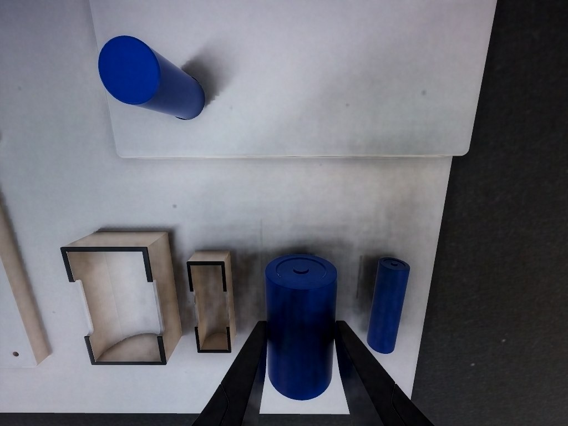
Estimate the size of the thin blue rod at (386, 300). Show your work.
Actual span ≈ 5.1 cm
Endpoints: (377, 352), (395, 258)
Span in pixels = √((395 − 377)² + (352 − 258)²) = 96 px
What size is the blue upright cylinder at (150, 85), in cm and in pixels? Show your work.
Actual span ≈ 3.7 cm
Endpoints: (101, 50), (194, 117)
Span in pixels = √((194 − 101)² + (117 − 50)²) = 115 px
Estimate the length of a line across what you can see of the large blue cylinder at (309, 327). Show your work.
Actual span ≈ 3.0 cm
Endpoints: (267, 327), (334, 327)
Span in pixels = 334 − 267 = 67 px
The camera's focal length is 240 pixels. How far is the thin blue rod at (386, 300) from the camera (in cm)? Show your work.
Distance from the camera = focal length × actual span / span in pixels = 240 × 5.1 / 96 = 12.8 cm
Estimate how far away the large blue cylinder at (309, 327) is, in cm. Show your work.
Distance from the camera = focal length × actual span / span in pixels = 240 × 3.0 / 67 = 10.7 cm
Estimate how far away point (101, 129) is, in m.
0.115
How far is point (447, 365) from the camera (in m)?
0.158
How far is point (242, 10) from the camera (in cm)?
9.0
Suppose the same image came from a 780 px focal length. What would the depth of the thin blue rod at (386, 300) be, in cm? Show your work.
Distance from the camera = focal length × actual span / span in pixels = 780 × 5.1 / 96 = 41.4 cm
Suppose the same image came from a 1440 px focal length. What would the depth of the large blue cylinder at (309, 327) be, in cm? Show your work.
Distance from the camera = focal length × actual span / span in pixels = 1440 × 3.0 / 67 = 64.5 cm
